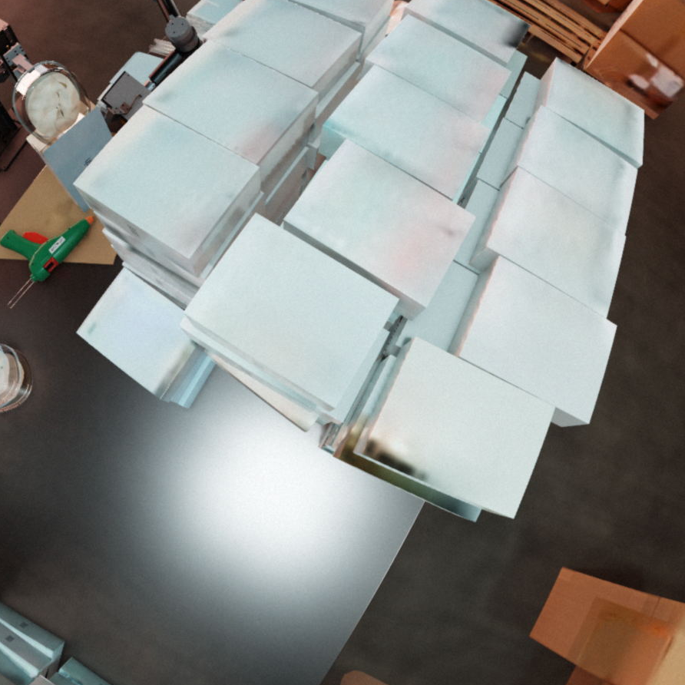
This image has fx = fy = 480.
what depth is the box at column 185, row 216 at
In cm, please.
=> 50.4cm
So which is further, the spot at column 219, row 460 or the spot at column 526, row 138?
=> the spot at column 219, row 460
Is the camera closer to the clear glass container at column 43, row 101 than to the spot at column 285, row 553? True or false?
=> true
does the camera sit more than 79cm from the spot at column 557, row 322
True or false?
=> false
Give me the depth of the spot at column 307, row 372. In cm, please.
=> 48.9cm
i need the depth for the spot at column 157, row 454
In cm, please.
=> 87.6cm
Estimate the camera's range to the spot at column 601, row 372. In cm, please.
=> 53.3cm
